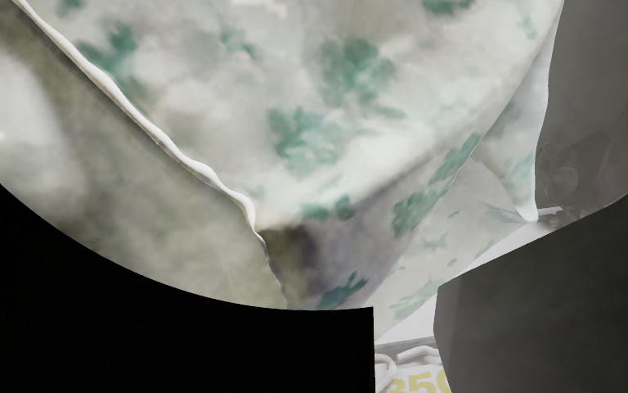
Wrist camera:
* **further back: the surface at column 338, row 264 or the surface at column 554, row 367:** the surface at column 338, row 264
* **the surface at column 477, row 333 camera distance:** 8.8 cm
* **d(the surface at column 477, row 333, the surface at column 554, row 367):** 2.5 cm
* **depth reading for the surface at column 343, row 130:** 9.8 cm
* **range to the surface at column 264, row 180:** 9.7 cm
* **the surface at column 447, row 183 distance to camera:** 11.3 cm
